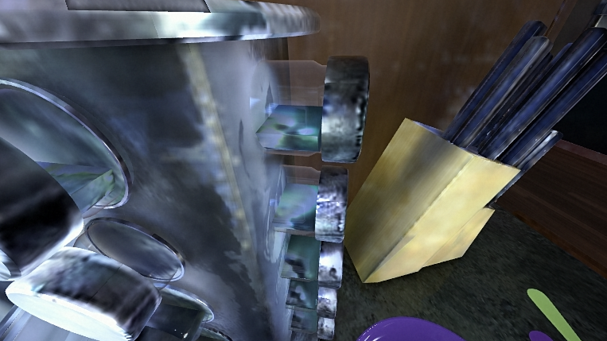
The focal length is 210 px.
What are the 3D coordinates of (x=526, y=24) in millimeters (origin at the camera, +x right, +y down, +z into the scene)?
(205, -134, 192)

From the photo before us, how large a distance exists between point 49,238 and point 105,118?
1.40 inches

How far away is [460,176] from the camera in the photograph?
0.216m

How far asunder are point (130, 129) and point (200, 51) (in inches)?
1.43

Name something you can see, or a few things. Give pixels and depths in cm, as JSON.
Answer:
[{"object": "knife", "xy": [556, 77], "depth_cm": 18.4}]

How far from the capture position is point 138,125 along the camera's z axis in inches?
2.55

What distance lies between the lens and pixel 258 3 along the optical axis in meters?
0.050

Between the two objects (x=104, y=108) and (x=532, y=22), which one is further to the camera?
(x=532, y=22)

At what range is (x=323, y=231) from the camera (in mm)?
114

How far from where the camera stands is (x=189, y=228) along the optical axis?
0.304ft

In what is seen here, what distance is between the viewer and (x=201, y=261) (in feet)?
0.351

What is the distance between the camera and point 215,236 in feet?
0.304

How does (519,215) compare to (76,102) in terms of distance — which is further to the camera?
(519,215)

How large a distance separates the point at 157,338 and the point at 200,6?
5.66 inches

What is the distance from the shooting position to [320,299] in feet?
0.578

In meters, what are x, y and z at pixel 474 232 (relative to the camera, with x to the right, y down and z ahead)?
(0.250, 0.091, 0.305)

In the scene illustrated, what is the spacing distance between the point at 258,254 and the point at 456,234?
0.307 metres
